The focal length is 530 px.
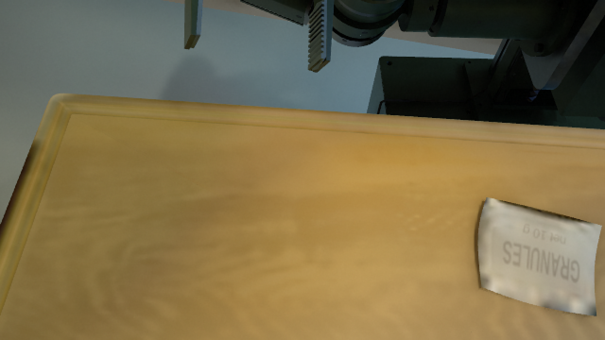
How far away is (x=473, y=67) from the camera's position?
3.514 feet

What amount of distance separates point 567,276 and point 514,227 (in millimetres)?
45

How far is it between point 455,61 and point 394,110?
19.4cm

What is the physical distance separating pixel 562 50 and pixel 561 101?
9.2cm

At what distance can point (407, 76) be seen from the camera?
3.505ft

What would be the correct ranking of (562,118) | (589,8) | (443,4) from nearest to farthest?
(589,8) → (443,4) → (562,118)

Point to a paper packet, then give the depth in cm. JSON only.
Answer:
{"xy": [566, 248], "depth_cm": 36.2}

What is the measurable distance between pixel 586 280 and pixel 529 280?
1.50 inches

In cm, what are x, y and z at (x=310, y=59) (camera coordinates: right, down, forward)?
(0.6, -8.2, 39.3)

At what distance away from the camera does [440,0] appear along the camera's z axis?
1.752ft

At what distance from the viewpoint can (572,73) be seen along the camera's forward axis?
23.27 inches

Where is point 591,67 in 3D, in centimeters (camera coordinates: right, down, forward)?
(30.2, -10.7, 55.6)

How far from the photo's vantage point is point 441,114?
40.05 inches

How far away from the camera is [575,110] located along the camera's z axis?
608mm

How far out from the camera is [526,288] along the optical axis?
346mm

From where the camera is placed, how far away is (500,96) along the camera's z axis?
37.64 inches

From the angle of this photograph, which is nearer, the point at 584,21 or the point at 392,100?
the point at 584,21

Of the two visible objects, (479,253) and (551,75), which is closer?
(479,253)
